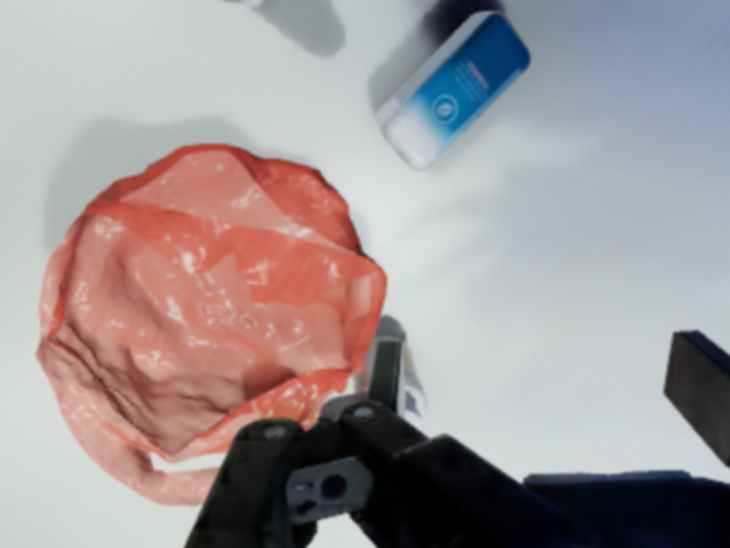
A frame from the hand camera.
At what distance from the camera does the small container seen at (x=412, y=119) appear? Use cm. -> 33.4 centimeters
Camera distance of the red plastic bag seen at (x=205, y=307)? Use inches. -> 17.0 inches
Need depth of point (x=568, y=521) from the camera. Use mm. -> 72 millimeters
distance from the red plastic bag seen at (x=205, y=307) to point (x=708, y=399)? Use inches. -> 14.6 inches
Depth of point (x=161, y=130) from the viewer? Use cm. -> 38.3 centimeters
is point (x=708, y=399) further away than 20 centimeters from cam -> no
